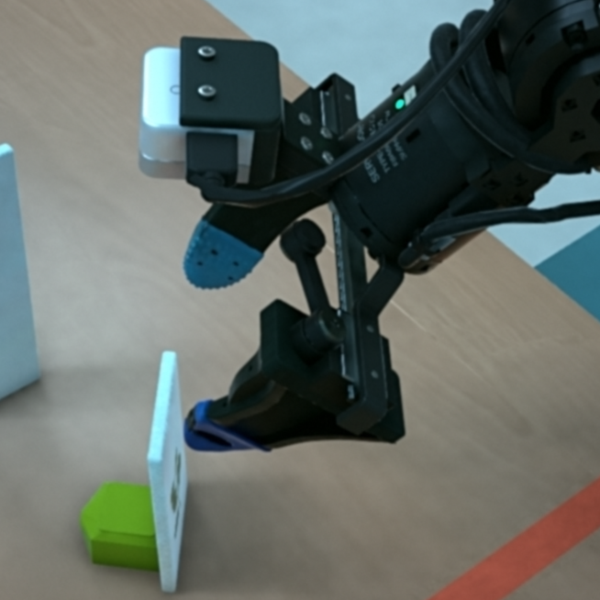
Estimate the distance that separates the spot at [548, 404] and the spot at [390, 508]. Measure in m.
0.104
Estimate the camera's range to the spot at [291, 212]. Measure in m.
0.636
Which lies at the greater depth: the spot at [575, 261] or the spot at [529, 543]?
spot at [575, 261]
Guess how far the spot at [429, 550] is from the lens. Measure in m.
0.726
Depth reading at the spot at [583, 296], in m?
0.917
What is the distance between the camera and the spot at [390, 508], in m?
0.740
